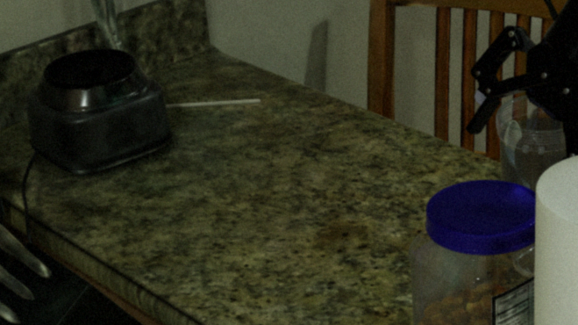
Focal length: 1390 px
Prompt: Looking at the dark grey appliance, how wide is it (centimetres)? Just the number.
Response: 19

